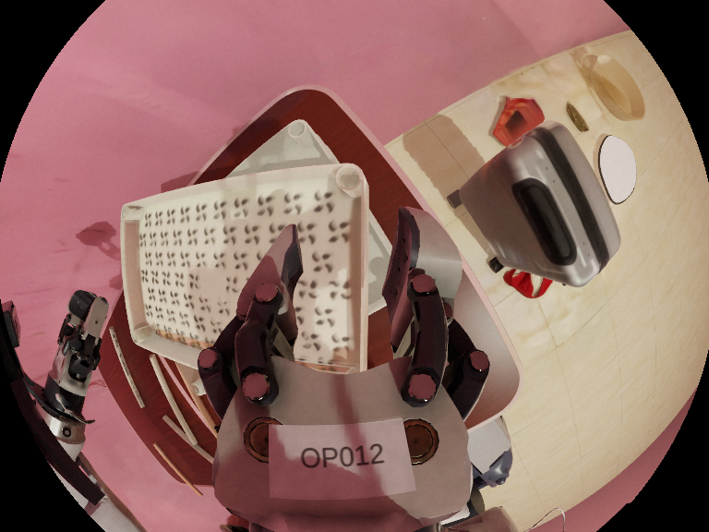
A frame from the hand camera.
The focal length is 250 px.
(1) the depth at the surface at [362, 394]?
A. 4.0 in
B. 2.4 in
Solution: B
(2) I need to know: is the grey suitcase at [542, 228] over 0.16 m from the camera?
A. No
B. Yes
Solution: B
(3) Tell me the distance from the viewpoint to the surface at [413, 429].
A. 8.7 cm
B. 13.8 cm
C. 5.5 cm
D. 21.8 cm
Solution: C
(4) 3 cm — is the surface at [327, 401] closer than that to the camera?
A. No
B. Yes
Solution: A
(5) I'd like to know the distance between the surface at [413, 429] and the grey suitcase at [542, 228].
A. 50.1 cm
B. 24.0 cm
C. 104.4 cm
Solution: A
